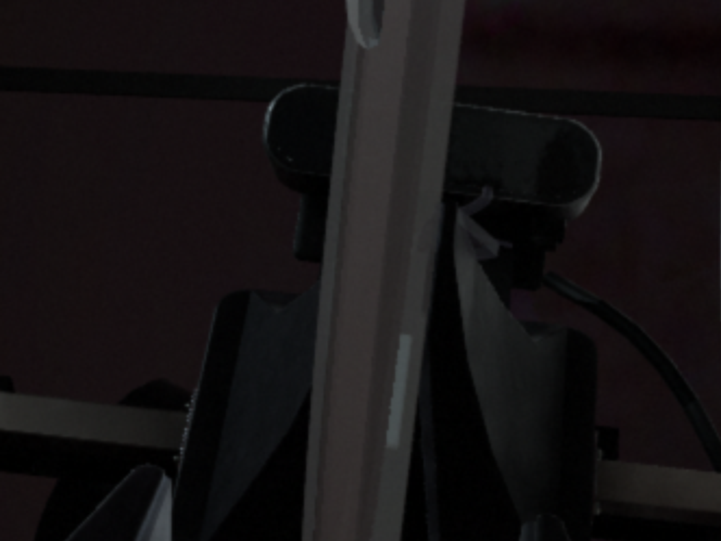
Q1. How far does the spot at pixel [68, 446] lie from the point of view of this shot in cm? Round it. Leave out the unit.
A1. 32

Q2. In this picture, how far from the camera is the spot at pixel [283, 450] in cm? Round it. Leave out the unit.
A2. 27

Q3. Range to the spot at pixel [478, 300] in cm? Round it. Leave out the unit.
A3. 27

